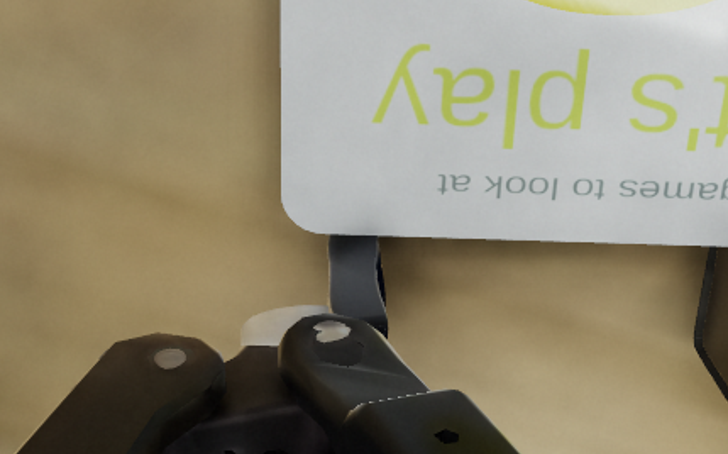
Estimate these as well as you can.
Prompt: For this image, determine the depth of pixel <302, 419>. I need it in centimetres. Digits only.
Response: 11.8

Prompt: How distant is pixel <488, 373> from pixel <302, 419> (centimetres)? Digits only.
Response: 6.6

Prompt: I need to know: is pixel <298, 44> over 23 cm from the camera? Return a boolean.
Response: False

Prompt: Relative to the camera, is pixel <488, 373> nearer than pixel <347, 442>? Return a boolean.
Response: False

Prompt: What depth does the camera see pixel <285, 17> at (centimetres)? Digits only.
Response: 14.2

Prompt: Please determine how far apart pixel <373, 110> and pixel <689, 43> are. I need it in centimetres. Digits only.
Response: 4.4

